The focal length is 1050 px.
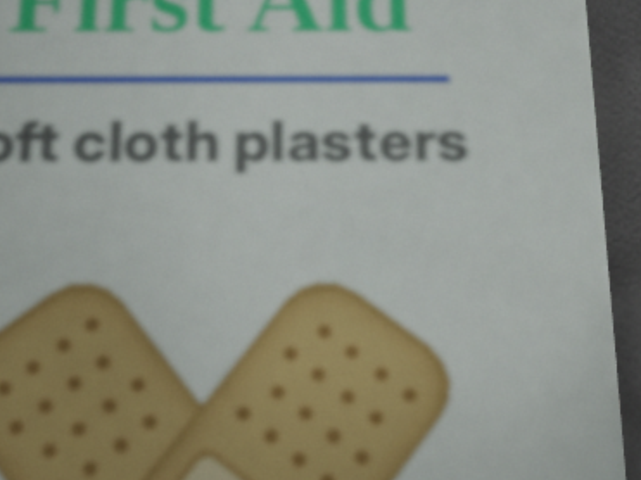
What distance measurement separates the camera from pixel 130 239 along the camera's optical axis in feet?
0.274

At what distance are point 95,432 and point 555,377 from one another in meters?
0.035

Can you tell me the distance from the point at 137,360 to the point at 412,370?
21 mm

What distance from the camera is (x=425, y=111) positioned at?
0.286 ft

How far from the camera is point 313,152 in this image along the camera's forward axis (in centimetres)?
8.6

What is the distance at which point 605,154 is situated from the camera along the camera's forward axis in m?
0.112

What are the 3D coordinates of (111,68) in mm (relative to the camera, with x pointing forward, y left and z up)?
(88, 17, 14)

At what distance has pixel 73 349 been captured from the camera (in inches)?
3.18

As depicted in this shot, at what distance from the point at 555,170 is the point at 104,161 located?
3.7 cm

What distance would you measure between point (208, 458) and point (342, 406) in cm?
1.1

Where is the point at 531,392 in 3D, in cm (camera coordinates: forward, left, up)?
(8.1, -1.6, -1.2)

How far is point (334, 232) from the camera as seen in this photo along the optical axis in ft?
0.276

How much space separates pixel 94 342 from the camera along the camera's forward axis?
81 mm

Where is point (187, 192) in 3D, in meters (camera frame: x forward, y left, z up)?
(0.085, 0.011, 0.004)

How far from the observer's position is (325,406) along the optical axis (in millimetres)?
80

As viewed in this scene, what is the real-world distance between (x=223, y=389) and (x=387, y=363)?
13 millimetres

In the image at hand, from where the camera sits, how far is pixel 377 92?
88mm

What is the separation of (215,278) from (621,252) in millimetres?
47
